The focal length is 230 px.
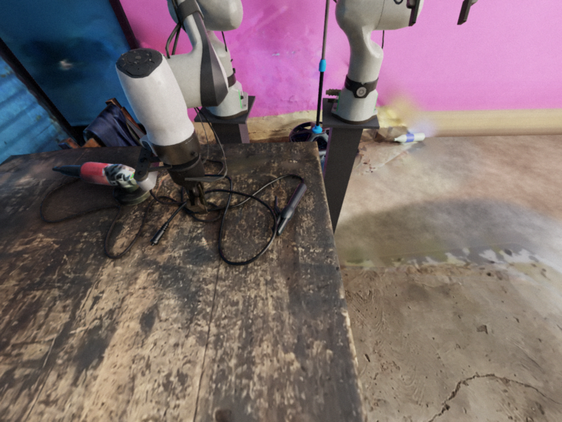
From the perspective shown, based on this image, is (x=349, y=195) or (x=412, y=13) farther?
(x=349, y=195)

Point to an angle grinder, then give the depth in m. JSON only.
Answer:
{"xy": [89, 174], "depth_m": 0.693}

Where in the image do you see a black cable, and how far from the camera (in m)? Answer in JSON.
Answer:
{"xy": [229, 262], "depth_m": 0.567}

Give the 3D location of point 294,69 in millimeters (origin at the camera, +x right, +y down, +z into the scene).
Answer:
(113, -1191, 1947)

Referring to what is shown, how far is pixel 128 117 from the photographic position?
4.102ft

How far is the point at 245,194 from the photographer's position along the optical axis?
67.7 cm

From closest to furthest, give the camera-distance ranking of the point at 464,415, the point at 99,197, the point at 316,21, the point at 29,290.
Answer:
the point at 29,290 → the point at 99,197 → the point at 464,415 → the point at 316,21

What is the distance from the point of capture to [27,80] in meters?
1.027

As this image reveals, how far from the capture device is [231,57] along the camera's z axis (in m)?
1.881

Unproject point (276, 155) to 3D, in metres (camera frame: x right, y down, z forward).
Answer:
(-0.015, -0.206, 0.854)

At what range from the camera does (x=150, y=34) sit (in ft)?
5.804

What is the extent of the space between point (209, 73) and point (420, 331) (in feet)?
5.112

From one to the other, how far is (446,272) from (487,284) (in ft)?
0.765

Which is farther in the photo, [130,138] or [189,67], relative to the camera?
[130,138]

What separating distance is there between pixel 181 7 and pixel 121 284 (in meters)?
0.597

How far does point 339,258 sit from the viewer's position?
1.581m

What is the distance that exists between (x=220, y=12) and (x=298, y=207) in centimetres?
64.2

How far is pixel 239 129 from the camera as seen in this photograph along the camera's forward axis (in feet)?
3.511

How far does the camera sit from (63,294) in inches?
21.47
